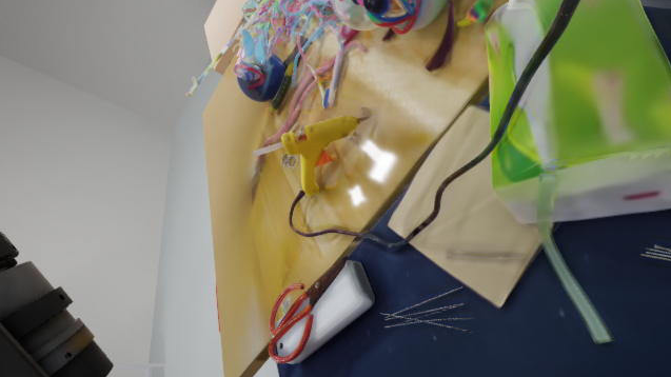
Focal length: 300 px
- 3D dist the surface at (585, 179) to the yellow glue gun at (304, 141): 12.0 in.
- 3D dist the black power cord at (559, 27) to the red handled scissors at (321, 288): 12.2 in.
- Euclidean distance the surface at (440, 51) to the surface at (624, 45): 8.1 in.
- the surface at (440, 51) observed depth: 14.5 in.
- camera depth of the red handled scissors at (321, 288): 13.9 in.
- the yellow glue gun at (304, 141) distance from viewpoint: 16.3 in.
